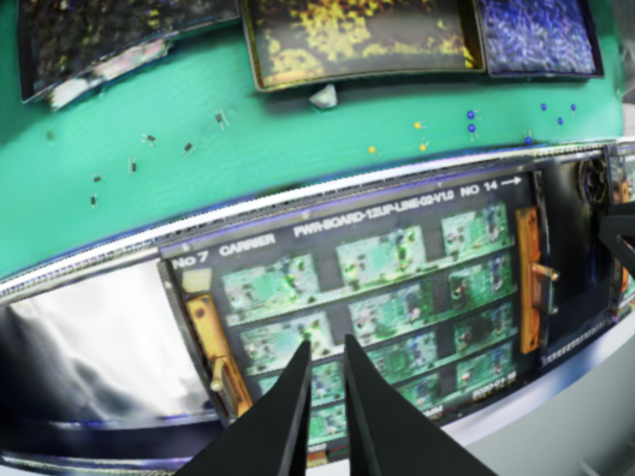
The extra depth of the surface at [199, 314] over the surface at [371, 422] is 156 mm.
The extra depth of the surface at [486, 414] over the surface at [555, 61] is 60 mm.
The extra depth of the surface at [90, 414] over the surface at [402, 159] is 108 mm.
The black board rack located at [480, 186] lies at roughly 230 mm from the camera.
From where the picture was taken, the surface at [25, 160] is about 167 mm away.
